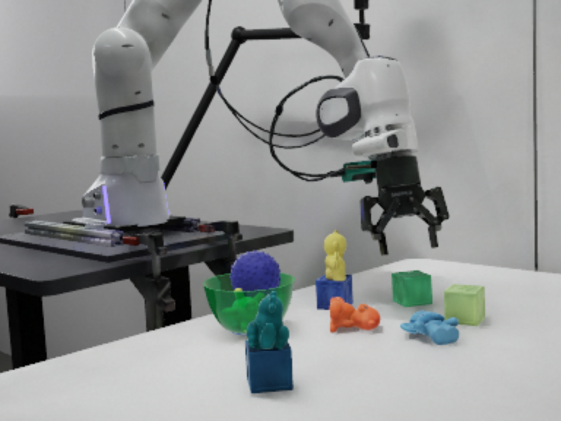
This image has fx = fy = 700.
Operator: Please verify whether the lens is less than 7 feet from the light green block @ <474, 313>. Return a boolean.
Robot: true
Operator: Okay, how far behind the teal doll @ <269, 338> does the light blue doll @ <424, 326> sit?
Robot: 0.6 feet
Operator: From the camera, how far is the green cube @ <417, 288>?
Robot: 4.1 feet
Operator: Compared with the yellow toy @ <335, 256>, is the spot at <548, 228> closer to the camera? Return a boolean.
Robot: false
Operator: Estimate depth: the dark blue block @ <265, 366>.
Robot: 2.9 feet
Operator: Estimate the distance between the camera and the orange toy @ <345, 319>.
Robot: 3.7 feet
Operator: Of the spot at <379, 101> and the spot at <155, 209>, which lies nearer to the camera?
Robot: the spot at <379, 101>
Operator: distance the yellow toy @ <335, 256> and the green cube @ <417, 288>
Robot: 0.5 feet
